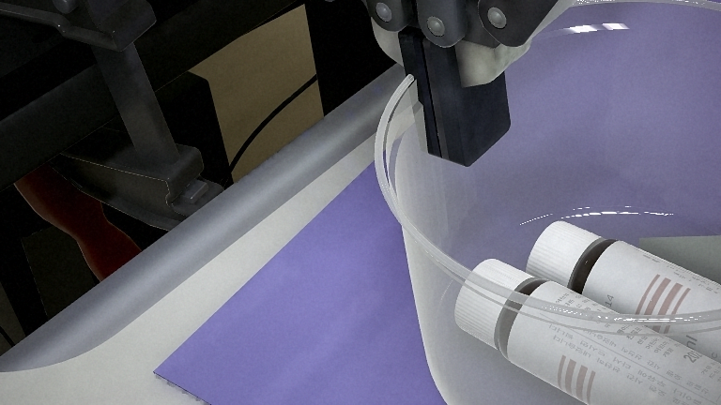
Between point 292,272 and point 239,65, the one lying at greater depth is point 239,65.
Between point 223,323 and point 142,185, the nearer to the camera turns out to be point 223,323.
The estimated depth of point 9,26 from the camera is forty centimetres.
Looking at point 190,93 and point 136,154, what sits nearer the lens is point 136,154.
